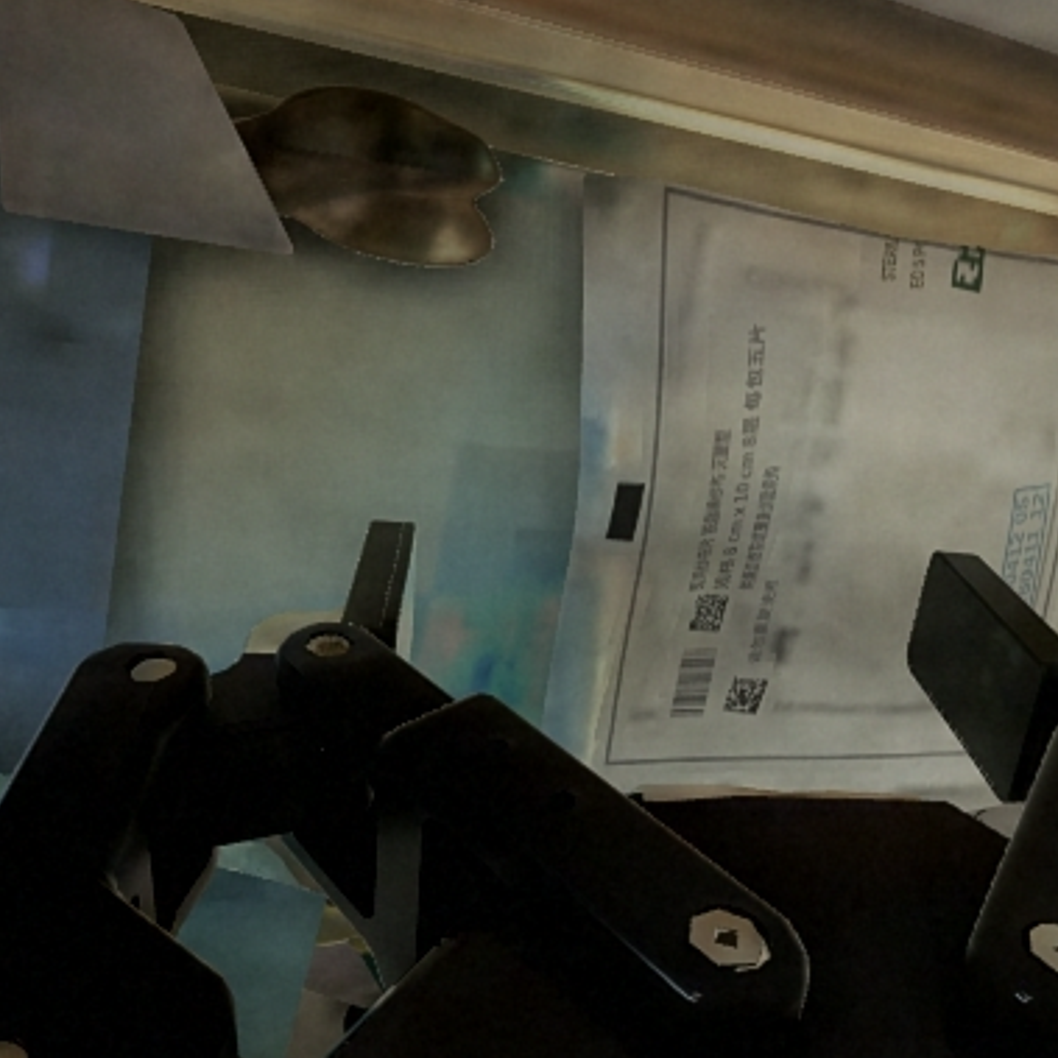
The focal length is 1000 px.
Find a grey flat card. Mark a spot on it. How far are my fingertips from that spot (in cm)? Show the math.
Where the fingertips would meet: at (657, 559), depth ≈ 17.3 cm
Grey flat card: at (90, 115), depth ≈ 13.4 cm
Ahead = object depth - fingertip depth = 13.4 - 17.3 = -3.9 cm
Right of the fingertips ≈ -8.2 cm
Down from the fingertips ≈ -6.2 cm
Straight-line distance = √(ahead² + right² + down²) = √((-3.9)² + (-8.2)² + (-6.2)²) = 11.0 cm
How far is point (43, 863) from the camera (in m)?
0.079
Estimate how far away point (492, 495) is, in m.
0.199
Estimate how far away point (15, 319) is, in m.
0.151
